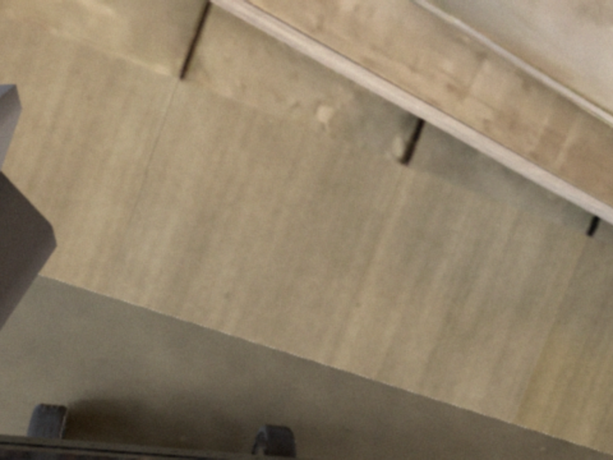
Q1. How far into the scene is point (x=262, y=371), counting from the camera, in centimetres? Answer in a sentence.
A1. The camera sees point (x=262, y=371) at a depth of 126.0cm.

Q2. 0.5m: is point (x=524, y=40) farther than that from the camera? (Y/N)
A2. N.

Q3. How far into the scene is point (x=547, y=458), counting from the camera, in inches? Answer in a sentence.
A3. Looking through the camera, point (x=547, y=458) is about 54.9in away.

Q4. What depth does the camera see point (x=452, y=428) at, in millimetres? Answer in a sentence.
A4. Measured from the camera, point (x=452, y=428) is 1347mm away.

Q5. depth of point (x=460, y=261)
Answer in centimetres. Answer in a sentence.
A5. The distance between the lens and point (x=460, y=261) is 37.0cm.

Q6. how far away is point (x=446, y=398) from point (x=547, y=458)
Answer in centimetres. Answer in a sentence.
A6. The distance from point (x=547, y=458) to point (x=446, y=398) is 114.0cm.

